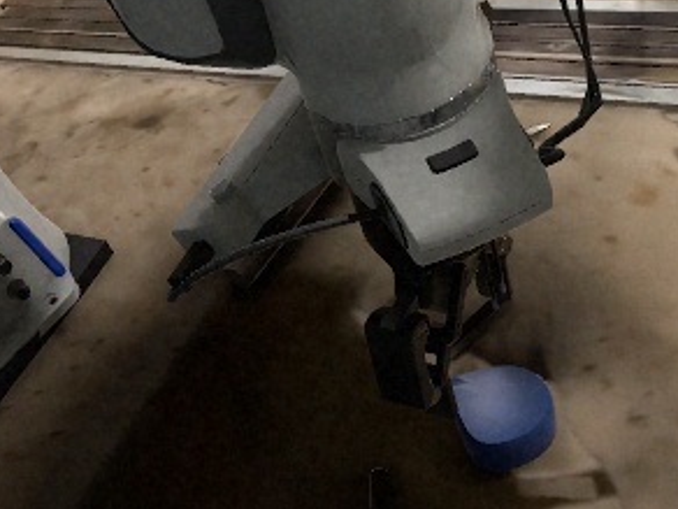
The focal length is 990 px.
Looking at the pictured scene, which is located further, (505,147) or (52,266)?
(52,266)

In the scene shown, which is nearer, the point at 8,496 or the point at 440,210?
the point at 440,210

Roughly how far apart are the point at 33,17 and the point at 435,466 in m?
0.819

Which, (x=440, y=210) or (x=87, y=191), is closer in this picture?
(x=440, y=210)

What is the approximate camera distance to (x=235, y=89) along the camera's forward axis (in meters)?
0.985

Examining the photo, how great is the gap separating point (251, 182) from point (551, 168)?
14.75 inches

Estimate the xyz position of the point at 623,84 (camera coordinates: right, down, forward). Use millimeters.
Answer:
(229, -136, 827)

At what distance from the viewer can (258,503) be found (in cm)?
63.9

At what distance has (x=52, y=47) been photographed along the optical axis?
1129mm

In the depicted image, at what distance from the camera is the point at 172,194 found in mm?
898

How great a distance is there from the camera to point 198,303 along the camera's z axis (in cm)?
78.7

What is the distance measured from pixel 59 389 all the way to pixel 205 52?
40.9 cm

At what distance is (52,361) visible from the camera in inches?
30.73

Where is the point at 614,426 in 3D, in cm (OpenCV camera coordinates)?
(16.9, 10.6, 61.8)

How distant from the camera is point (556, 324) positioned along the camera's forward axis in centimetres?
68.5

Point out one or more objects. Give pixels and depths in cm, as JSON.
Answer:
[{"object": "blue teardrop-shaped block", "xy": [514, 407], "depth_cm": 60.5}]

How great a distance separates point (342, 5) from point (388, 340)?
17.8 centimetres

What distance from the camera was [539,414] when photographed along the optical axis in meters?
0.598
